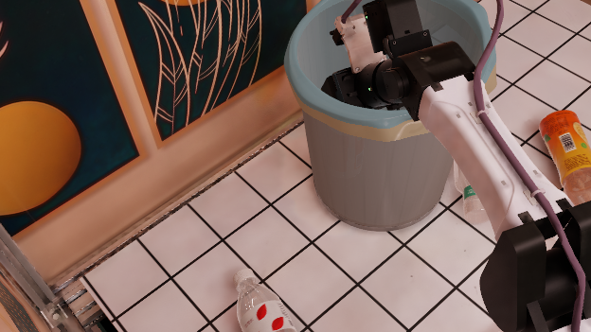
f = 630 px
- Report the depth value at the orange plastic bottle at pixel (564, 138).
a) 3662 mm
b) 6974 mm
c) 1923 mm
d) 1010 mm
- d
- Report the depth value at pixel (496, 305).
a) 1267 mm
b) 611 mm
c) 2627 mm
d) 5445 mm
- b
- Report the depth value at pixel (216, 0).
a) 1369 mm
b) 2103 mm
c) 891 mm
- c
- Report the depth value at pixel (450, 178).
a) 1944 mm
b) 1043 mm
- b
- Report the depth value at pixel (456, 267).
a) 626 mm
b) 938 mm
- b
- Report the depth value at pixel (288, 2).
a) 538 mm
b) 996 mm
- b
- Could you estimate how far pixel (359, 93) is from the camera?
a) 835 mm
b) 2577 mm
c) 1467 mm
d) 475 mm
- a
- Q: distance between pixel (456, 267) and the orange plastic bottle at pixel (564, 138)?
a) 279 mm
b) 146 mm
c) 40 mm
d) 76 mm
- a
